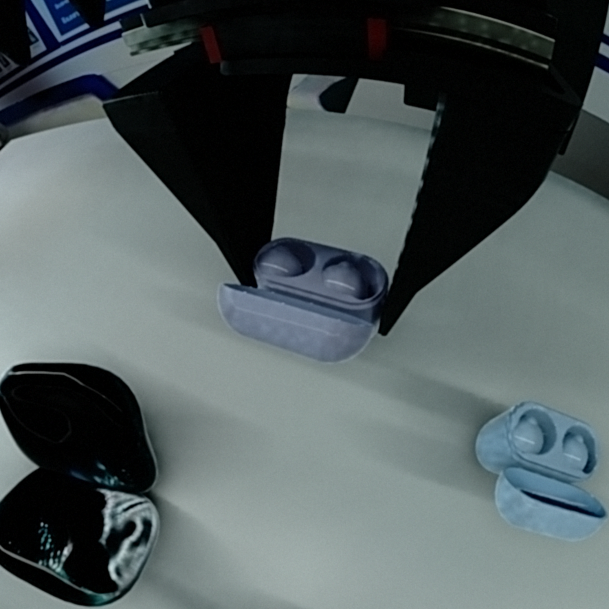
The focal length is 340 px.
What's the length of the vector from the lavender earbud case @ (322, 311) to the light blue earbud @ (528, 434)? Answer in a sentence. The lavender earbud case @ (322, 311) and the light blue earbud @ (528, 434) sit about 0.077 m from each other.
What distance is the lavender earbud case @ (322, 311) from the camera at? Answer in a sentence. The lavender earbud case @ (322, 311) appears at a camera distance of 0.101 m.
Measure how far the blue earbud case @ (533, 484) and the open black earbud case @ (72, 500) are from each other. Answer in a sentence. The blue earbud case @ (533, 484) and the open black earbud case @ (72, 500) sit about 0.167 m from each other.
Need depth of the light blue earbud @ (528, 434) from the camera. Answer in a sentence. Relative to the camera, the light blue earbud @ (528, 434) sits at a depth of 0.085 m.
